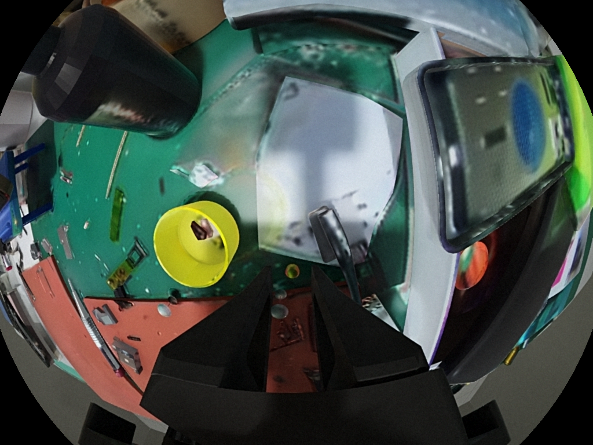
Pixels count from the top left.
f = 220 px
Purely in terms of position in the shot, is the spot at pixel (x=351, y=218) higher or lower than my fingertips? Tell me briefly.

In the shot, the spot at pixel (x=351, y=218) appears higher than the fingertips.

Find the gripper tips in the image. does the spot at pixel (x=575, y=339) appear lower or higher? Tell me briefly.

The spot at pixel (x=575, y=339) is lower in the image.

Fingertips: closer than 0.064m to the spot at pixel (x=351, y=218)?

Yep

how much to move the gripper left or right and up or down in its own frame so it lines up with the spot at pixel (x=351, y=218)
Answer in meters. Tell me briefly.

It's 0.032m right and 0.027m up.

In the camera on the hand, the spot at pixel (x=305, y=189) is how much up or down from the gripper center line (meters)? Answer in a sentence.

According to the wrist camera, the spot at pixel (x=305, y=189) sits relative to the claw's center line at 0.042m up.

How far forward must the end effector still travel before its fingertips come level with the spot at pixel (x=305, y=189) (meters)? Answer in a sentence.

Counting only the direction the gripper points, the spot at pixel (x=305, y=189) is ahead of the jaw tips by 0.017m.

